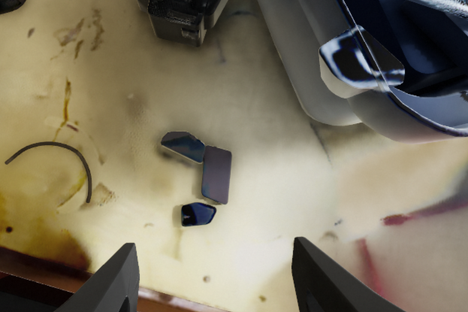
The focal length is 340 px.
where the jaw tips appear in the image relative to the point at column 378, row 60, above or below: below
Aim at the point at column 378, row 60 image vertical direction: up
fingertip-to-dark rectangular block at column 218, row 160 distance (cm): 12
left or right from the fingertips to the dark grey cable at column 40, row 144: left
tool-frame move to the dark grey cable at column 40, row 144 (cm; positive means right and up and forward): -11, -3, 13
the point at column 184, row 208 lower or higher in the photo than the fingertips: higher
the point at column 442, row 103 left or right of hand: right
